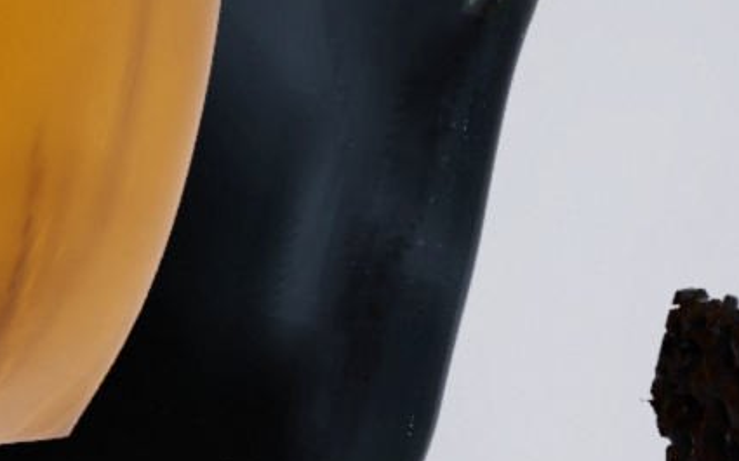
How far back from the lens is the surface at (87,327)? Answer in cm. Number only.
27.5

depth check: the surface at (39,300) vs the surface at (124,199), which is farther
surface at (124,199)

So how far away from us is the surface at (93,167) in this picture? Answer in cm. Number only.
20.9

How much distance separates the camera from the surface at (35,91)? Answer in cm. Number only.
16.4

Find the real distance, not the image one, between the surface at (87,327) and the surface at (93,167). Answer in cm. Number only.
8.7

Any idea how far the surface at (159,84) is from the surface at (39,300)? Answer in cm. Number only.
7.5

